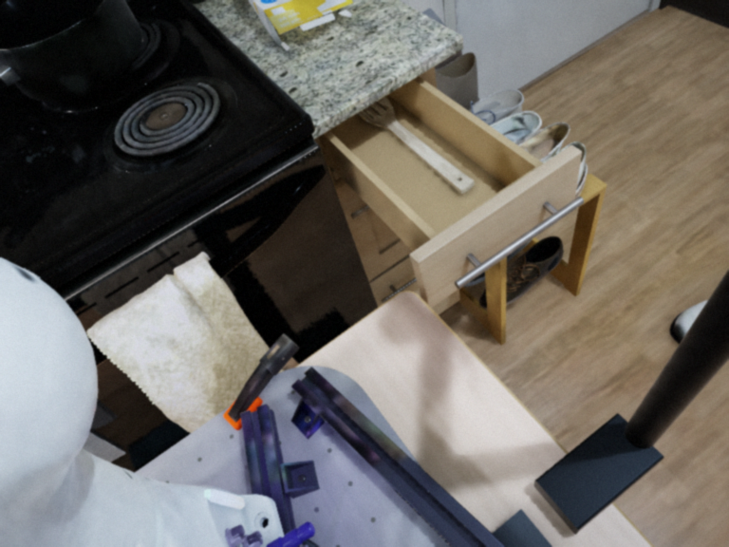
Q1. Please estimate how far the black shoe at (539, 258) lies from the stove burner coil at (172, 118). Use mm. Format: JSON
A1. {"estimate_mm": 1031}

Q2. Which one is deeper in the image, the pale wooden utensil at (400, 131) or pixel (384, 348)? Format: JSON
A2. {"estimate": "pale wooden utensil at (400, 131)"}

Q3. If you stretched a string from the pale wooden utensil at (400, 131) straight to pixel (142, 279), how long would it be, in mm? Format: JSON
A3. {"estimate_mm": 458}

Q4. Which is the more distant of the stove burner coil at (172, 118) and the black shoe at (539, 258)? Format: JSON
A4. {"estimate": "black shoe"}

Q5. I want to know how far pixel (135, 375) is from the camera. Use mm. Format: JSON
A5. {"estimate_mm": 600}

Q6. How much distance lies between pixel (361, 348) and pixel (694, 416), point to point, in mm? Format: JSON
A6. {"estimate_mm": 1006}

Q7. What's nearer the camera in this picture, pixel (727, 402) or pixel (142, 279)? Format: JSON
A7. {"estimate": "pixel (142, 279)"}

